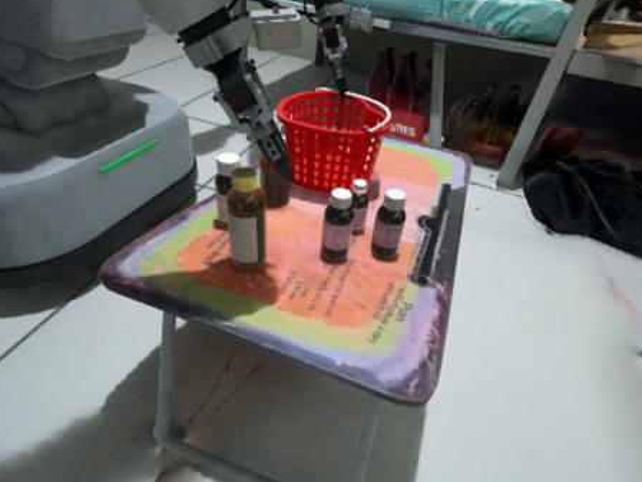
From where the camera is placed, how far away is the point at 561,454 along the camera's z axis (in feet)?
2.049

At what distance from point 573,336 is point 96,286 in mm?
1046

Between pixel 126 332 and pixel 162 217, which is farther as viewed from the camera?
pixel 162 217

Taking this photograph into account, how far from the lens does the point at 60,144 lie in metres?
0.709

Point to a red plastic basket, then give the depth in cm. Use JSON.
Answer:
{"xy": [311, 169], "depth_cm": 65.7}

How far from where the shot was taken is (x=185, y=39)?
1.105 feet

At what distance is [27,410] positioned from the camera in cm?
61.2

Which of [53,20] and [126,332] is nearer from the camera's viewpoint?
[53,20]

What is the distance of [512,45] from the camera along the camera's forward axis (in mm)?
1077

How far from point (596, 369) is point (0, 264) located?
3.774 feet

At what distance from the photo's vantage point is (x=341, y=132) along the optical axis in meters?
0.589

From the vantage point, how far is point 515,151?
1.231 m

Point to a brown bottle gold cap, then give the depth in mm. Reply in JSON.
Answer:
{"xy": [241, 243], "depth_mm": 492}

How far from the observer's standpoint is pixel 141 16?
69.0cm

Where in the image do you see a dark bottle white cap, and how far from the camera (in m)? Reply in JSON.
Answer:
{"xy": [383, 225], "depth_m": 0.526}

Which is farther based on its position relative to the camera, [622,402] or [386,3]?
[386,3]

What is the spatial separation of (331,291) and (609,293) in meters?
0.869

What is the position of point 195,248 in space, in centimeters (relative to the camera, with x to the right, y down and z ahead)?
(-17.6, 1.1, 54.5)

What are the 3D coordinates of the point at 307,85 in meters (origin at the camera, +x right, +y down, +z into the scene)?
(-0.068, -0.812, 1.992)

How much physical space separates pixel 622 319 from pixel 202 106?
161.4 centimetres
